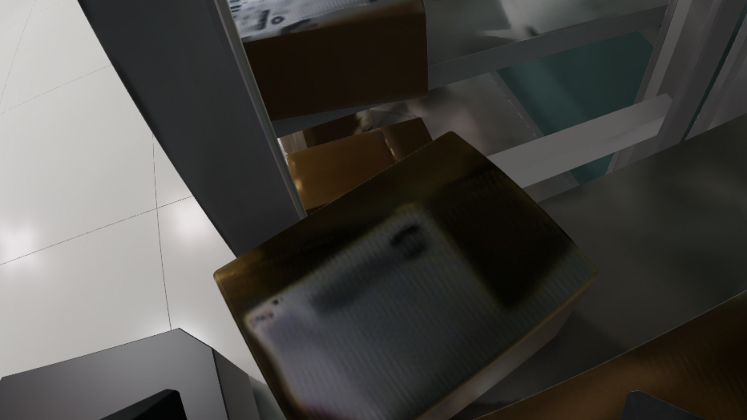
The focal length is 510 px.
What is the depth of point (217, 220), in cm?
18.6
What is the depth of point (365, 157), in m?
0.60
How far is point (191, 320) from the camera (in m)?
1.15
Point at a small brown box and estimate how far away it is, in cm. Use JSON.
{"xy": [336, 302], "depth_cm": 16.6}
